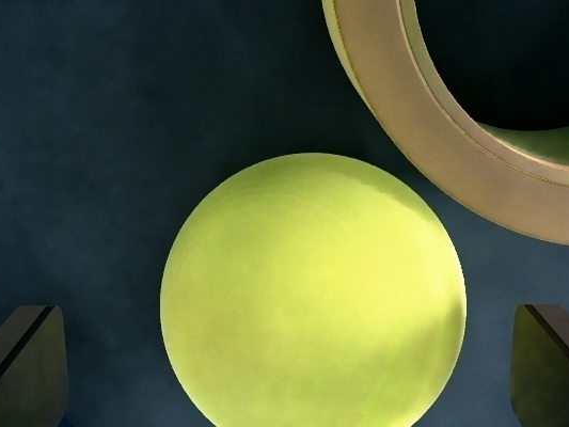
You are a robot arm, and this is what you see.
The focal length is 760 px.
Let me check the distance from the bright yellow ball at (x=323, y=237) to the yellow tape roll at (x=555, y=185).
Best guess: 1.7 inches.
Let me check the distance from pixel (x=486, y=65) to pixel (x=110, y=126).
Best guess: 3.6 inches.
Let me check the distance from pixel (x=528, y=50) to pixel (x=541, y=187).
Best guess: 2.2 inches.
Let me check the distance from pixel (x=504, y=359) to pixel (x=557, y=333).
Best guess: 3.2 inches.
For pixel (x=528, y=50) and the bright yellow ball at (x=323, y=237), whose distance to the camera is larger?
Pixel (x=528, y=50) is further.
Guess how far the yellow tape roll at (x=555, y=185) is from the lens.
5.5 inches, roughly.
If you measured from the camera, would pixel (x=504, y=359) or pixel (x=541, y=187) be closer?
It looks like pixel (x=541, y=187) is nearer.
